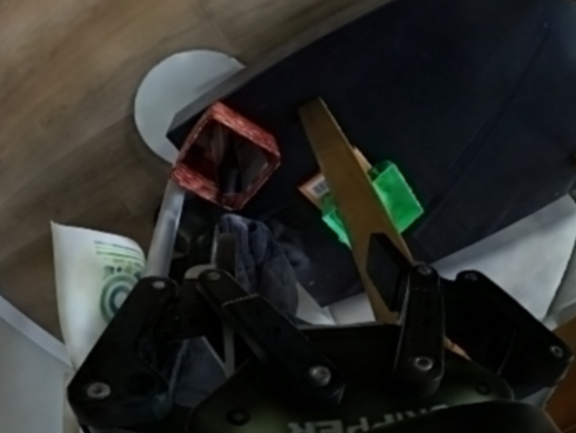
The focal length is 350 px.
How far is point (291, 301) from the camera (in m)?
0.524
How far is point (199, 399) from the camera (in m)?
0.305
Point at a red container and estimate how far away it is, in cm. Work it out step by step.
Location: (189, 152)
Edges: (204, 198), (251, 121)
Span in pixels = sqrt((251 - 204)^2 + (198 - 121)^2) = 90 px
True span ≈ 14.3 cm
Distance = focal length * true span / span in pixels = 350 * 14.3 / 90 = 55.6 cm
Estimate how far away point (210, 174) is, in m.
0.600
